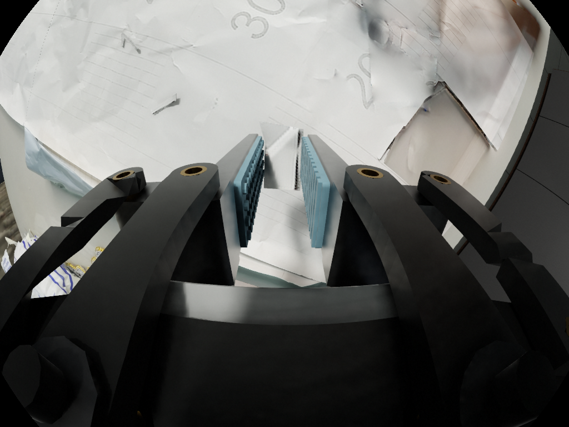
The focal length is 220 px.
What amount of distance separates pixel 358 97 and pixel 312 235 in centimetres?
14.3

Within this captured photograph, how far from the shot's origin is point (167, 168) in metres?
0.18

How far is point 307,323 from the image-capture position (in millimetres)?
22

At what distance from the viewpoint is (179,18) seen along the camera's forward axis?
0.381 feet

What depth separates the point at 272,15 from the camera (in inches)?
4.75

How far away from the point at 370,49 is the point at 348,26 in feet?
0.09

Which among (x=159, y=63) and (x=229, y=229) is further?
(x=159, y=63)

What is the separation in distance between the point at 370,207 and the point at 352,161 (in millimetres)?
164

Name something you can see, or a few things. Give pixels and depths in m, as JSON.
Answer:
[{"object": "small paper scrap", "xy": [282, 177], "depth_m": 0.118}]

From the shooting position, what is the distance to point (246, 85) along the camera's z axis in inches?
5.95

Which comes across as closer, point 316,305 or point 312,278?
point 316,305

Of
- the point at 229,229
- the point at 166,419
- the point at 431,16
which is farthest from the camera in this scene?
the point at 431,16

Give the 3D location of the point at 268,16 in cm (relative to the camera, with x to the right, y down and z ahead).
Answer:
(-1.2, -14.7, 12.1)

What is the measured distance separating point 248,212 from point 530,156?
1.78 meters

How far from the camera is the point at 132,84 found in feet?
0.46

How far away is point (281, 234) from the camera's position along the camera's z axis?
215mm

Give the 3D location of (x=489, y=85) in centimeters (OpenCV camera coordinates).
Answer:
(20.8, -13.0, 13.1)

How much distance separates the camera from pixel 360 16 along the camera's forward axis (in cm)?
11.9
